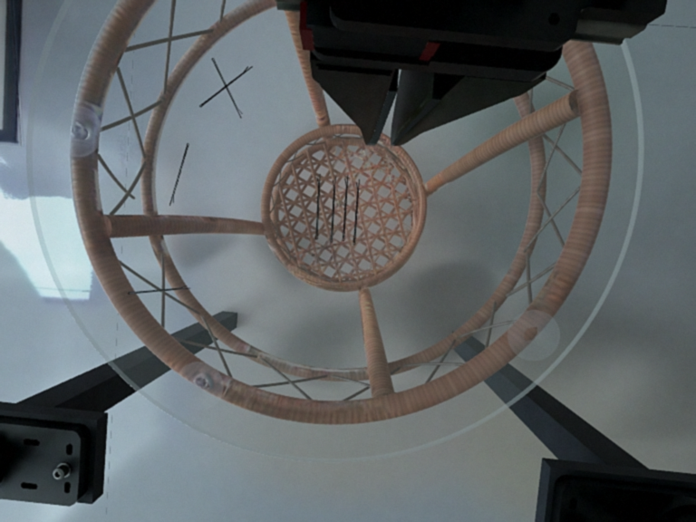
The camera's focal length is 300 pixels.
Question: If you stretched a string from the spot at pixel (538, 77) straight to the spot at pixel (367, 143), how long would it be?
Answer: 8 cm

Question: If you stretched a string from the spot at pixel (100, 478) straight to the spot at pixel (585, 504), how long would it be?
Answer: 44 cm

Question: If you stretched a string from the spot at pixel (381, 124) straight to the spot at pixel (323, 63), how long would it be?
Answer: 5 cm

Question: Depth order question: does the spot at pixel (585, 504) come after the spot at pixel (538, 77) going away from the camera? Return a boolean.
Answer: true

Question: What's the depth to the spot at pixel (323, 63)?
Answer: 8 cm

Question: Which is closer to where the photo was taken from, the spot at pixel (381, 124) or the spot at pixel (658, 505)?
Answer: the spot at pixel (381, 124)

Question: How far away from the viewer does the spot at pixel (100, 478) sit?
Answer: 28 cm

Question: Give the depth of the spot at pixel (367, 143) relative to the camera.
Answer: 15 cm

